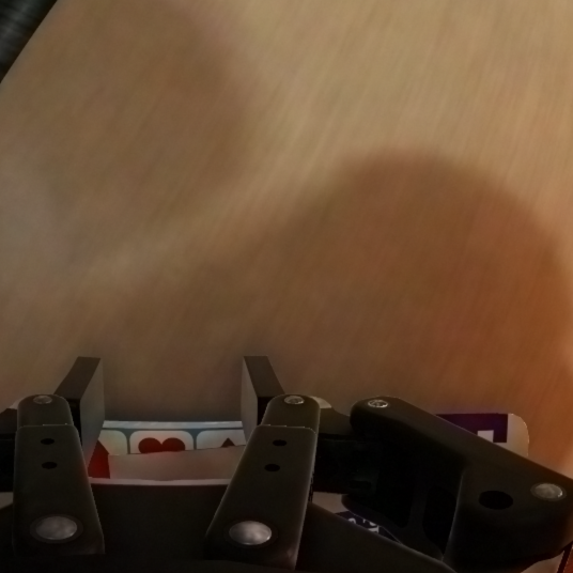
<question>how far between the surface at column 269, row 29 and the surface at column 350, row 352</question>
<answer>roughly 13.2 centimeters</answer>
<question>How far back from the lens is the surface at column 350, row 352?</question>
<answer>roughly 20.4 centimeters</answer>
<question>Report the depth value at the surface at column 338, row 349.</question>
<answer>roughly 20.3 centimeters</answer>
<question>between the surface at column 269, row 29 and the surface at column 35, row 491 which is further from camera</question>
<answer>the surface at column 269, row 29</answer>
